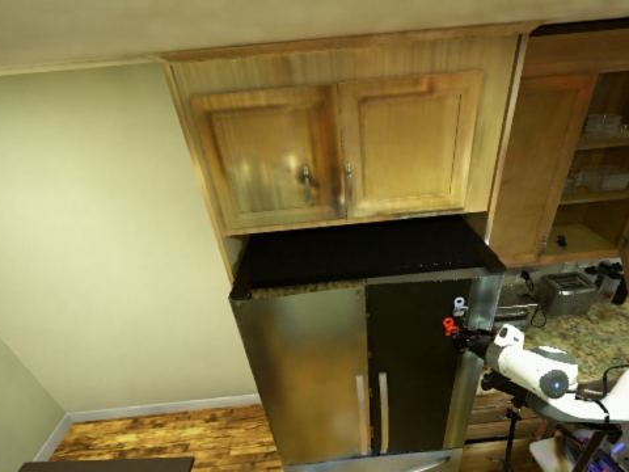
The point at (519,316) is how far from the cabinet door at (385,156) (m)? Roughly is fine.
I get 1.4 meters.
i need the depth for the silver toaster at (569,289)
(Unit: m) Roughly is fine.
1.7 meters from the camera.
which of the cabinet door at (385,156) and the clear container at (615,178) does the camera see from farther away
It would be the clear container.
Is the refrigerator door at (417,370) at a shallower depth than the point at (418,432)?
yes
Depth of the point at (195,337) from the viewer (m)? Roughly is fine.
Somewhere near 2.2 meters.
